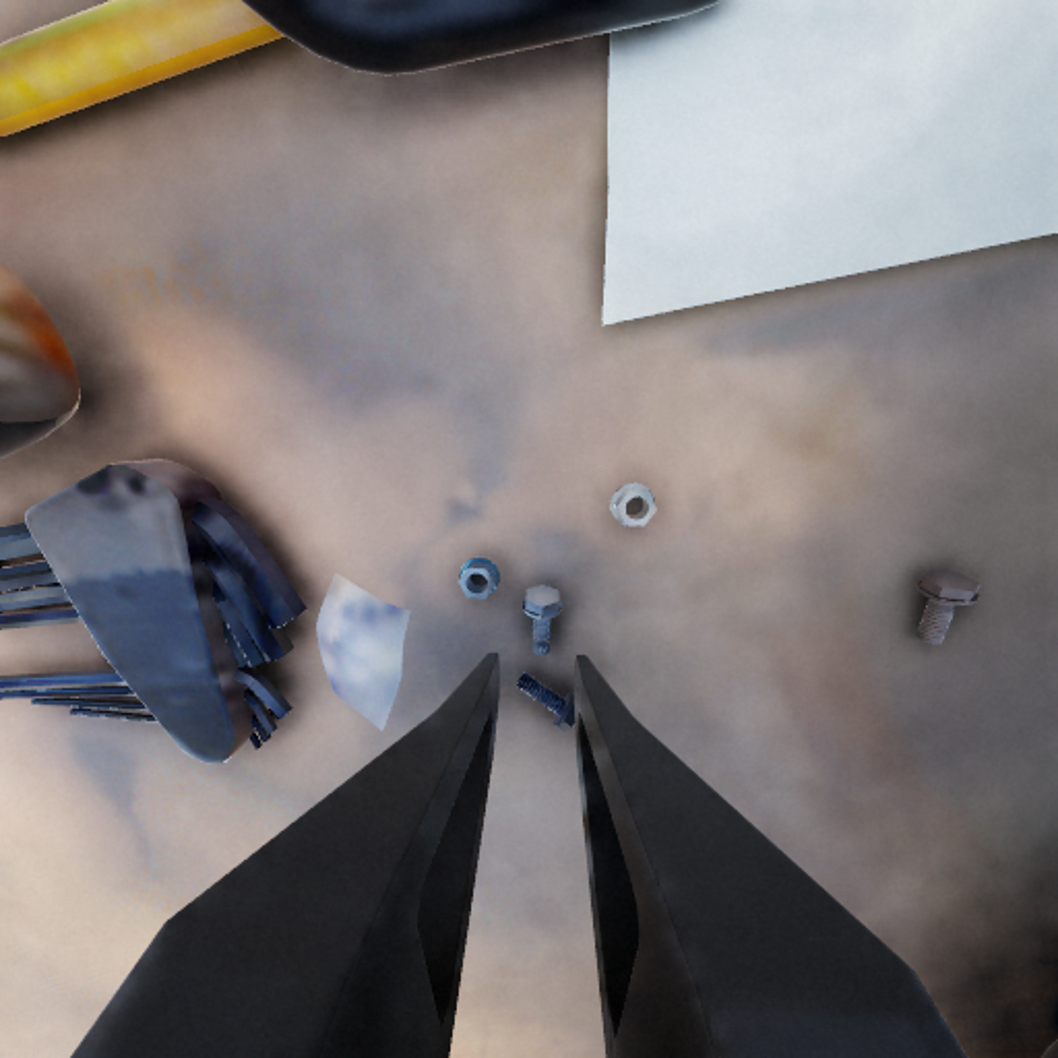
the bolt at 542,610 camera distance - 10.6 cm
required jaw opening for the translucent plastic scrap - 2.9 cm
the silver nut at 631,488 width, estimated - 1.2 cm
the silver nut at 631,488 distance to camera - 10.6 cm
